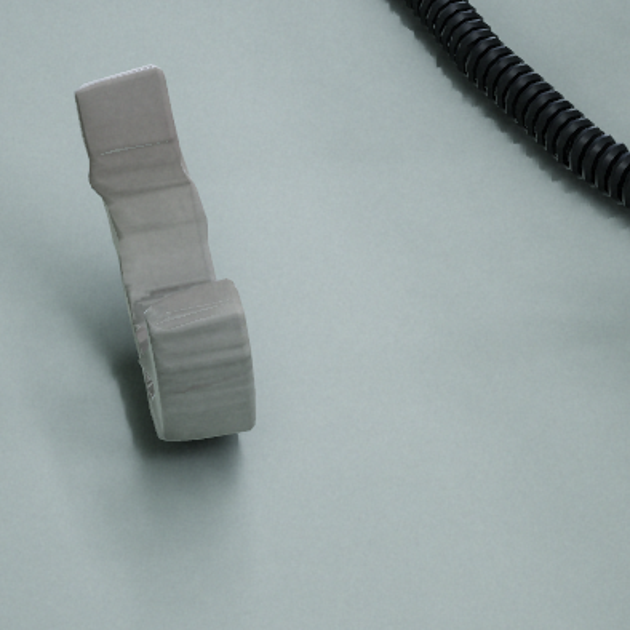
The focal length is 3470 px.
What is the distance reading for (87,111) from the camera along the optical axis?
603 millimetres

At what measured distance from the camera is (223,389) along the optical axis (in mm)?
576

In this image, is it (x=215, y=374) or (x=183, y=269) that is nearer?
(x=215, y=374)

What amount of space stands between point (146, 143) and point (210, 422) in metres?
0.053

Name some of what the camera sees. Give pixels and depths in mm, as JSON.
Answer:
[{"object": "black coiled cord", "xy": [587, 157], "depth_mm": 661}, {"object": "gray curved block", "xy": [157, 251], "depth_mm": 609}]

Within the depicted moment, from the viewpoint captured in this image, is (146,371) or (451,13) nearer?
(146,371)

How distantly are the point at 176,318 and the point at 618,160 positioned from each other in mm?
124

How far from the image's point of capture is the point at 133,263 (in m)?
0.610

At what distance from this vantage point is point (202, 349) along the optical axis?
1.867 ft

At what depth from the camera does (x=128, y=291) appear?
2.002 ft

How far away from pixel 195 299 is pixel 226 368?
0.012 m

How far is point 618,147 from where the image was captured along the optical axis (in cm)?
66.1

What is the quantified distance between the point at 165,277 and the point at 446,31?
4.33 inches

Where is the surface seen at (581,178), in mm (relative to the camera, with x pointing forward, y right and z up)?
(667, 51, 26)

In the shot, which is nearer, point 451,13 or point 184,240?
point 184,240

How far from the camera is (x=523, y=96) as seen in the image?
674 millimetres

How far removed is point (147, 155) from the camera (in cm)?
60.5

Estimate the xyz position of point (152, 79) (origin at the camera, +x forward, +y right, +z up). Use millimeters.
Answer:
(602, -28, 41)
